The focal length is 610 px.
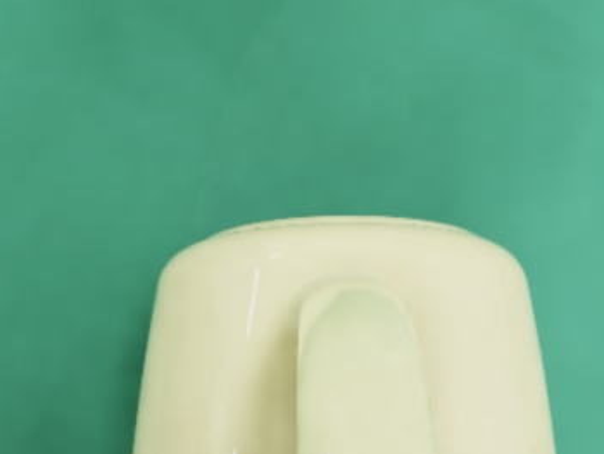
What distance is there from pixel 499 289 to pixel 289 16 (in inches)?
4.94

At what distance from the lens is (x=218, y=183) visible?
20.0cm

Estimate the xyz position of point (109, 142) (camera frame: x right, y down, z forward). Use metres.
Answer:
(-0.060, -0.028, 0.197)

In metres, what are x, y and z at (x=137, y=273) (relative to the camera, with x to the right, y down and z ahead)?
(-0.051, 0.013, 0.199)

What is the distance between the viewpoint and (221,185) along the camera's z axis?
0.656 feet

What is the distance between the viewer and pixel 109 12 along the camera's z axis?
7.71 inches

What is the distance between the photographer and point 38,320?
0.194m

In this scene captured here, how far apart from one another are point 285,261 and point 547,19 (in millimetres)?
157

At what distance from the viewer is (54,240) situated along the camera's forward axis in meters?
0.196

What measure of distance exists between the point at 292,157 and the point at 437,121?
0.052 metres

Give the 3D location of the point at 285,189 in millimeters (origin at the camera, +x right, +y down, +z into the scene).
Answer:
(-5, -13, 202)

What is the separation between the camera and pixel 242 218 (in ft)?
0.659

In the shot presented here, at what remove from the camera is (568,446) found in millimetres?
209

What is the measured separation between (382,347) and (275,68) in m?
0.142

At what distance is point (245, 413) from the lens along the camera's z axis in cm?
10.5

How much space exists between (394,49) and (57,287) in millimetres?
132

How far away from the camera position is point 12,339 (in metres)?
0.193
